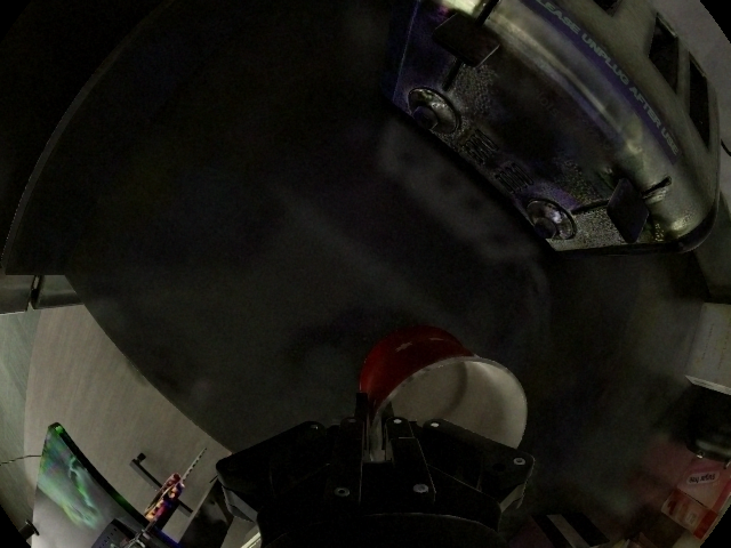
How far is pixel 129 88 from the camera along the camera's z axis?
19.4cm

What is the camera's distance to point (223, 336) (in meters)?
0.257

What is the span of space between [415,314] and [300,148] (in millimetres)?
188

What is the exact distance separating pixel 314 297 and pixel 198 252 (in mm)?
123

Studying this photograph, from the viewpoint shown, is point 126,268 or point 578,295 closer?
point 126,268

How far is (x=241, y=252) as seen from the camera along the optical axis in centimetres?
25.8

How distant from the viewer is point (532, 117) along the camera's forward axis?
15.0cm

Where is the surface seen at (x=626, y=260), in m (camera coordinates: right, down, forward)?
(0.337, -0.017, 0.280)

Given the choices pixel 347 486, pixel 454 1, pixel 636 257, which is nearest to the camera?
pixel 347 486

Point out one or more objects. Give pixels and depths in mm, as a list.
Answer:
- silver toaster (637, 154): 107 mm

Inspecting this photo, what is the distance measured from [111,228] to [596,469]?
2.373ft

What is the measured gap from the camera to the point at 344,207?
0.263 meters

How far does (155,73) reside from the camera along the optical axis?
0.690 ft

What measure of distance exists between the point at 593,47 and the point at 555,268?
0.232m

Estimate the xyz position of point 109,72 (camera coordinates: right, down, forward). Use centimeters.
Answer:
(-24.0, -18.9, 15.7)

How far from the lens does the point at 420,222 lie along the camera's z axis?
266 millimetres

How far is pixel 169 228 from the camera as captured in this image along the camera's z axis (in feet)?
0.834

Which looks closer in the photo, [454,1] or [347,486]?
[347,486]
